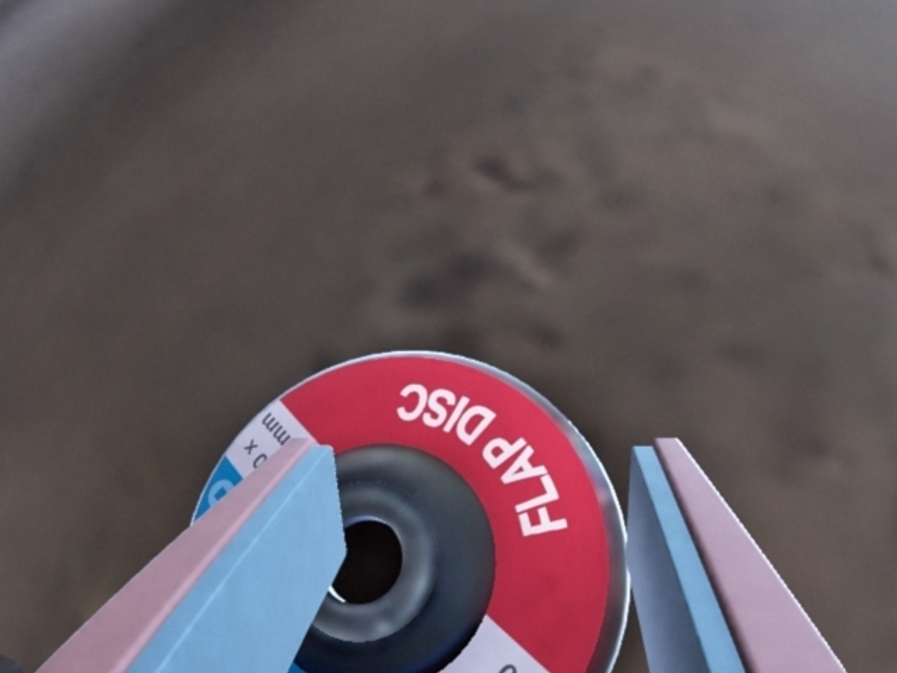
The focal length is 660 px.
distance from fingertips to the spot at pixel column 529, row 104?
Answer:
Around 124 mm, I'd say.
distance from fingertips to the spot at pixel column 232, row 97?
Answer:
Around 189 mm, I'd say.
distance from fingertips to the spot at pixel column 571, row 49?
Answer:
Around 150 mm, I'd say.
